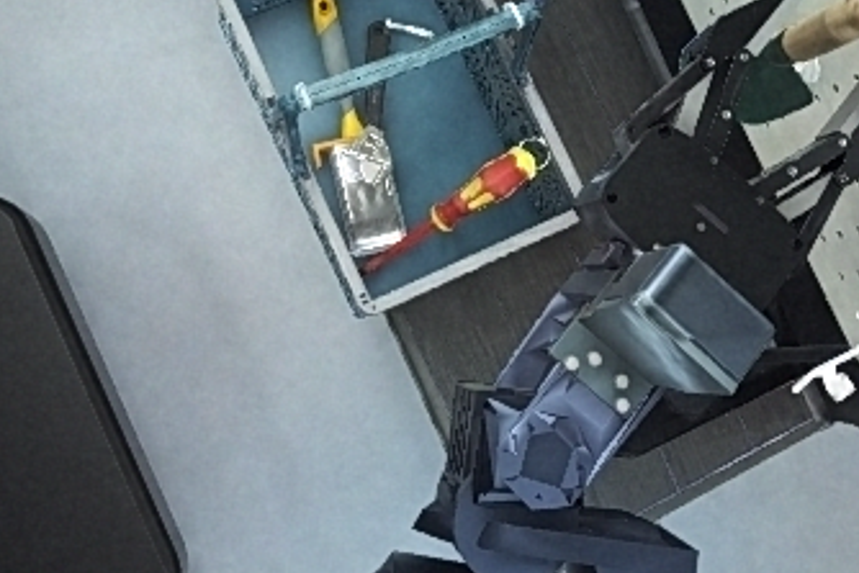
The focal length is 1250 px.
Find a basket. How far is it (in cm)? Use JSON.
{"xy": [433, 137], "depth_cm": 112.3}
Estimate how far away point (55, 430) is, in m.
1.493
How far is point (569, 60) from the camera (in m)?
1.166
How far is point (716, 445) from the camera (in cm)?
112.4
